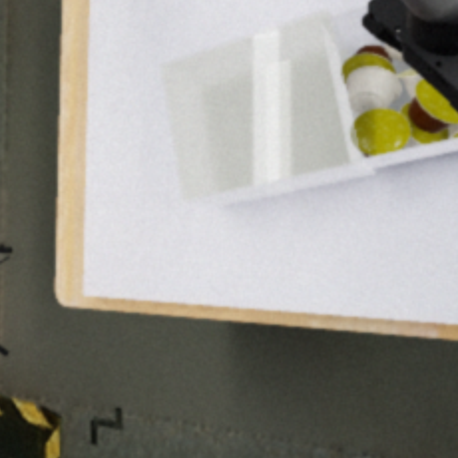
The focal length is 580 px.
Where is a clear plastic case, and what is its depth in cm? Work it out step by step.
Pixel: (269, 100)
Edge pixels: (171, 139), (346, 92)
Apparent size = sqrt((346 - 171)**2 + (139 - 92)**2) = 181 px
True size ~ 18.4 cm
Distance = focal length * true size / apparent size = 580 * 18.4 / 181 = 59.0 cm
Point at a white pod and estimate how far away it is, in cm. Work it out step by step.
Pixel: (361, 82)
Edge pixels: (367, 65), (379, 107)
Apparent size = sqrt((379 - 367)**2 + (107 - 65)**2) = 44 px
True size ~ 4.5 cm
Distance = focal length * true size / apparent size = 580 * 4.5 / 44 = 59.3 cm
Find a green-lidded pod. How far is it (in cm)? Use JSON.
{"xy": [371, 54], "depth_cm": 59.0}
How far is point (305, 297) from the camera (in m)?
0.659
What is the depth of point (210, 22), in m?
0.738
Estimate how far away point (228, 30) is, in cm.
72.6
